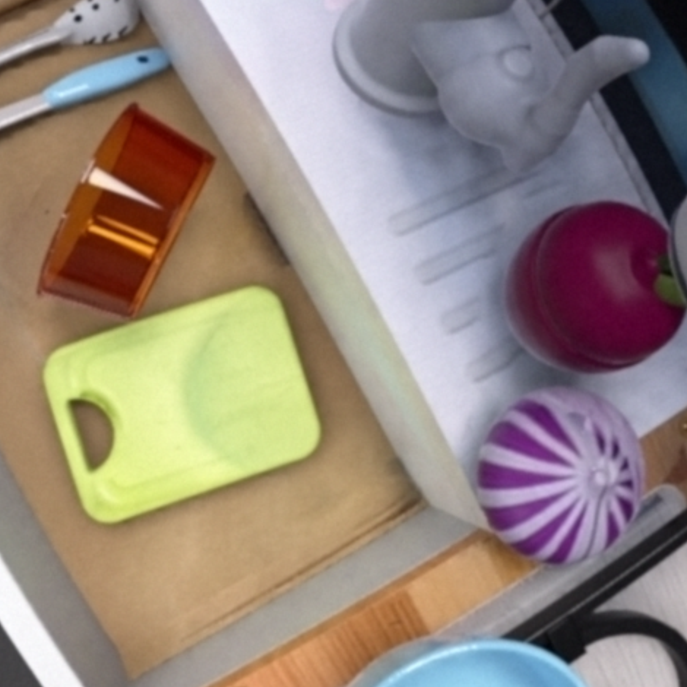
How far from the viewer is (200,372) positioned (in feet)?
0.936

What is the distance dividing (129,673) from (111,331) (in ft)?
0.485

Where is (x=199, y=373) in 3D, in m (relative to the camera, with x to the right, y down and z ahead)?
(-0.061, 0.012, 0.285)

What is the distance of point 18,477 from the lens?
26.8 cm

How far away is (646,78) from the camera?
0.211 metres

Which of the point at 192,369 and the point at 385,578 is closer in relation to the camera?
the point at 385,578

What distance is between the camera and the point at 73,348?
0.275 metres

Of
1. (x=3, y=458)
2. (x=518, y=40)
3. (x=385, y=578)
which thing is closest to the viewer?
(x=518, y=40)

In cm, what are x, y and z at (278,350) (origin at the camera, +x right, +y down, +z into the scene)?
(-2.8, 0.3, 29.4)

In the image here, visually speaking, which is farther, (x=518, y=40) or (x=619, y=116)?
(x=619, y=116)

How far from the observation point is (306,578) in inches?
10.88

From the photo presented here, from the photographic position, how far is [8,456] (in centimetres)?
26.8

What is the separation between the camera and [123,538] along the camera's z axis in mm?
275

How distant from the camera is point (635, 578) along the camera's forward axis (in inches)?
8.45

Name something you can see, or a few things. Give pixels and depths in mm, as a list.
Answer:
- slotted spoon (113,10): 307 mm
- orange container (117,238): 221 mm
- grey faucet handle (510,86): 179 mm
- stove burner grate (553,627): 206 mm
- green cutting board (217,392): 286 mm
- dark red onion (598,257): 176 mm

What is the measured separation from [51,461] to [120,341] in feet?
0.198

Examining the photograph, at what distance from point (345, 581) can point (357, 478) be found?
0.192ft

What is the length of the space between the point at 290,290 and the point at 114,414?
0.316ft
